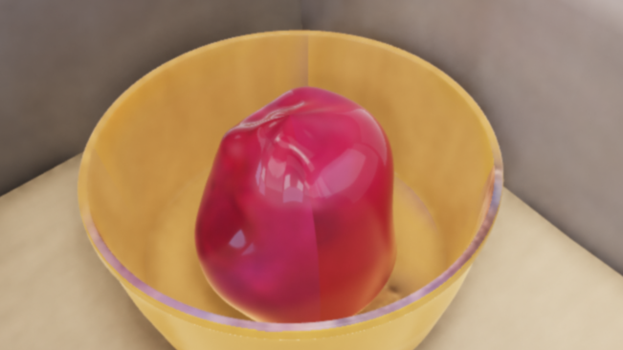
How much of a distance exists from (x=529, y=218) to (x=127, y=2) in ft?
0.347

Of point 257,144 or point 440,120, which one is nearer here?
point 257,144

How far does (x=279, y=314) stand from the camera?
6.79 inches

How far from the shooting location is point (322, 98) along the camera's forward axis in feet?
0.556

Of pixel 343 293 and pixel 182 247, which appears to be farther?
pixel 182 247

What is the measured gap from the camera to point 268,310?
6.75 inches

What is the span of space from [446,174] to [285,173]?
48 millimetres

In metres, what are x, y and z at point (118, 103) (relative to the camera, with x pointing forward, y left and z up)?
(0.181, 0.040, 0.015)

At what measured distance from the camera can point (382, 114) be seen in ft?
0.663

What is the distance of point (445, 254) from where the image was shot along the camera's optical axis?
19.0cm

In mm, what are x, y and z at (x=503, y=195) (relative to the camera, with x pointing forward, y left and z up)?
(207, -46, -5)

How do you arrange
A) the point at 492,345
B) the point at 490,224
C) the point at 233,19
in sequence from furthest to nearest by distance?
the point at 233,19
the point at 492,345
the point at 490,224

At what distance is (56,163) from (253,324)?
92 millimetres

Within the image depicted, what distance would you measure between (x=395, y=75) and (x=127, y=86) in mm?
67

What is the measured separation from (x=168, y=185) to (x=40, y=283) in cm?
3.5

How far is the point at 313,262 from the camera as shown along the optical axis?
164 mm

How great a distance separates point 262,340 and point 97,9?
0.090 m

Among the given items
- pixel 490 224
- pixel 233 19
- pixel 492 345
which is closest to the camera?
pixel 490 224

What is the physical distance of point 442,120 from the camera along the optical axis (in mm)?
189

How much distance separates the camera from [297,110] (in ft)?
0.533

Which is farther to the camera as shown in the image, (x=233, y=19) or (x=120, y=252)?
(x=233, y=19)

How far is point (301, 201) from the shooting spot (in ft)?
0.516

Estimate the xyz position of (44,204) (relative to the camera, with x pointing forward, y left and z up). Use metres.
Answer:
(0.205, 0.063, -0.007)
